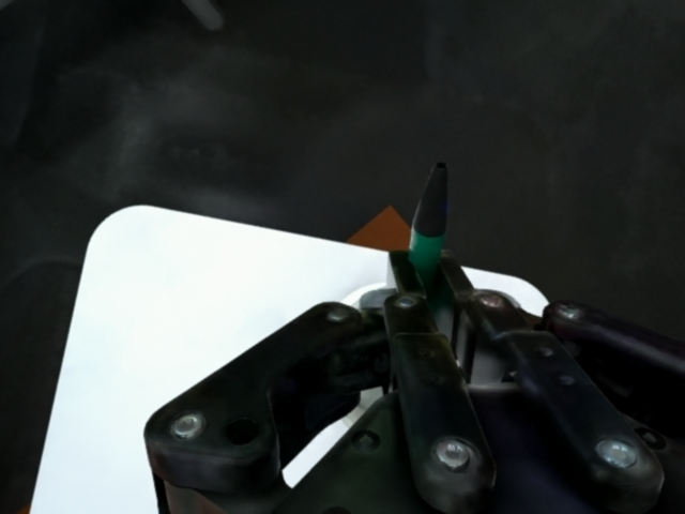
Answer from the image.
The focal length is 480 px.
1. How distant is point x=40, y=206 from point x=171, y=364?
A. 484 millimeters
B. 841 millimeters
B.
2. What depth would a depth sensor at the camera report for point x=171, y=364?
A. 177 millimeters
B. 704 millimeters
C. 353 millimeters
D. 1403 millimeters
C.
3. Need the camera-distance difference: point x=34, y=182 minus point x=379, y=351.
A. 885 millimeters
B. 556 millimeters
A.
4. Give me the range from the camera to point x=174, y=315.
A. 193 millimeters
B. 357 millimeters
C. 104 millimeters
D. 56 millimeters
B.
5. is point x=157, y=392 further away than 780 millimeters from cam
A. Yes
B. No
B.
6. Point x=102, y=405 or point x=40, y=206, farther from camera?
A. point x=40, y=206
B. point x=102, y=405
A.
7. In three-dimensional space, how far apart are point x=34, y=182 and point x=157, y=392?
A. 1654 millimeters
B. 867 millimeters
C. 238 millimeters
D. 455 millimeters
B.
